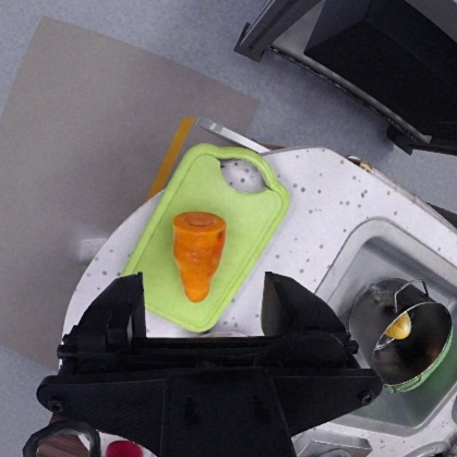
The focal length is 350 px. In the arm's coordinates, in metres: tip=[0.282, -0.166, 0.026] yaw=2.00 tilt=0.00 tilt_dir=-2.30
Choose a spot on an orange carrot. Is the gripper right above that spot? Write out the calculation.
Orange carrot: at (193, 245)
Going straight down, the gripper lands at: (199, 256)
Error right in the image ≈ -0.004 m
Error up in the image ≈ 0.006 m
Image right, in the arm's axes = (cos(yaw), sin(yaw)) = (cos(2.00), sin(2.00)) = (-0.416, 0.909)
Image up, in the arm's axes = (-sin(yaw), cos(yaw)) = (-0.909, -0.416)
Move = error right × image right + error up × image up = -0.004 × (-0.416, 0.909) + 0.006 × (-0.909, -0.416) = (-0.004, -0.006) m
Target = tip + move = (0.282, -0.166) + (-0.004, -0.006) = (0.278, -0.172) m
Distance to move = √((-0.004)² + (-0.006)²) = 0.007 m
Lined up (within 0.02 m)? 0.007 < 0.02, so yes
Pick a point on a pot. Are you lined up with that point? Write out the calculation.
Pot: at (427, 316)
Going straight down, the gripper lands at: (199, 256)
Error right in the image ≈ 0.254 m
Error up in the image ≈ -0.104 m
Image right, in the arm's axes = (cos(yaw), sin(yaw)) = (cos(2.00), sin(2.00)) = (-0.416, 0.909)
Image up, in the arm's axes = (-sin(yaw), cos(yaw)) = (-0.909, -0.416)
Move = error right × image right + error up × image up = 0.254 × (-0.416, 0.909) + (-0.104) × (-0.909, -0.416) = (-0.011, 0.274) m
Target = tip + move = (0.282, -0.166) + (-0.011, 0.274) = (0.271, 0.108) m
Distance to move = √((-0.011)² + 0.274²) = 0.274 m
Lined up (within 0.02 m)? 0.274 ≥ 0.02, so no
